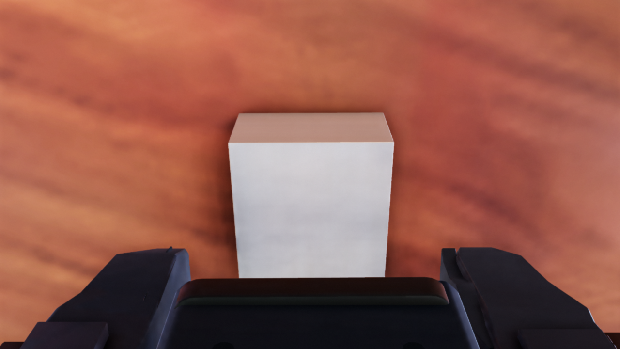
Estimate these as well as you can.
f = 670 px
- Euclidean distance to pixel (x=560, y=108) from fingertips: 6.1 centimeters.
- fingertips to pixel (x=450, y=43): Right: 2.7 centimeters, up: 4.4 centimeters, forward: 1.5 centimeters.
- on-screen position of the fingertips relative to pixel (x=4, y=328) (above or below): Above.
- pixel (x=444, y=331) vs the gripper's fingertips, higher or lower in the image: Lower.
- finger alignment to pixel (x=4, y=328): Left: 7.2 centimeters, down: 2.3 centimeters.
